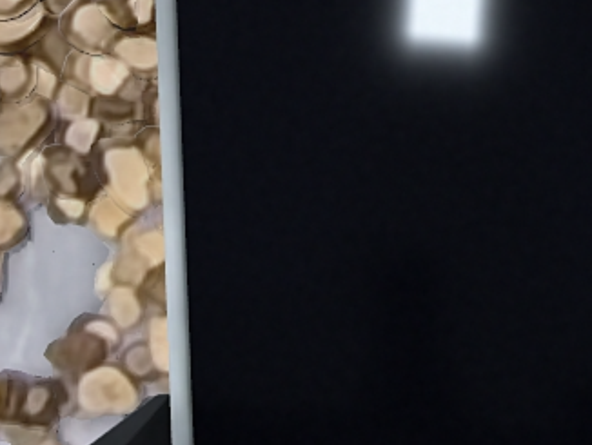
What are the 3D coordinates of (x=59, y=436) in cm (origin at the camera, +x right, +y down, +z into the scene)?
(-6.4, 6.1, 19.2)

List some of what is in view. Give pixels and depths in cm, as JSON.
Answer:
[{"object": "black phone", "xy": [413, 411], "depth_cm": 9.9}]

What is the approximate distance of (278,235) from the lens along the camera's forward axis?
0.11 meters

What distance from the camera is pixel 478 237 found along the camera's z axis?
100mm

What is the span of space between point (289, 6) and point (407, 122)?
27mm

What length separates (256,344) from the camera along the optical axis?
10.5 centimetres

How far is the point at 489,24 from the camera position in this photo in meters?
0.10

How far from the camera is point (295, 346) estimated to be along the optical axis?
104 mm

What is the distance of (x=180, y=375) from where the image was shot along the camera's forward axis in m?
0.11

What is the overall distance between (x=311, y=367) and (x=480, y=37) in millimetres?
62

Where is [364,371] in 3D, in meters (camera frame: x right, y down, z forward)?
(0.012, 0.025, 0.101)

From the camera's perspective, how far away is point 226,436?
0.10 metres

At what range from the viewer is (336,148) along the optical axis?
0.346ft
